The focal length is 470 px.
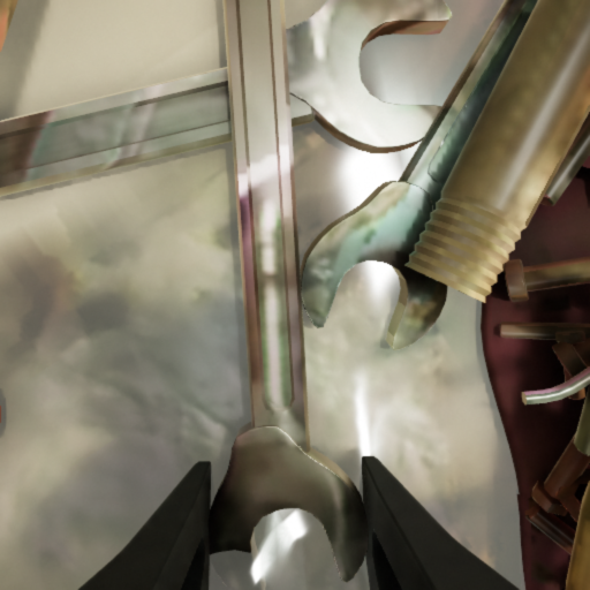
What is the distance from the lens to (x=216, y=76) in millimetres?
94

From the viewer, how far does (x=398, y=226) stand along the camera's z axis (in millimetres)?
95

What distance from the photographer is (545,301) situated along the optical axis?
0.319 feet

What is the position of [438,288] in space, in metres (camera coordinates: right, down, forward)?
(0.030, -0.001, 0.098)

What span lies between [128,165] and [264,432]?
0.062 m

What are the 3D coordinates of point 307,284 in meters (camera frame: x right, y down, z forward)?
(0.002, -0.002, 0.096)

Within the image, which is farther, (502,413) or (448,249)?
(502,413)

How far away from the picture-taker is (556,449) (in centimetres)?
10.1

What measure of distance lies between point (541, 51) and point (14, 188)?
102mm

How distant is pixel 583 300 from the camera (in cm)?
9.4

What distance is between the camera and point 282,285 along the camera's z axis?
93mm

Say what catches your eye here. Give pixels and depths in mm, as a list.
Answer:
- silver open end wrench (263, 110): 91 mm
- beige threaded pipe (559, 40): 76 mm

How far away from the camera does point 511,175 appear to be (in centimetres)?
7.8

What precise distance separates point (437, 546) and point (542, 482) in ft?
0.164

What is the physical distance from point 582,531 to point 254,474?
0.203 feet

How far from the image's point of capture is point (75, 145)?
9.6 centimetres
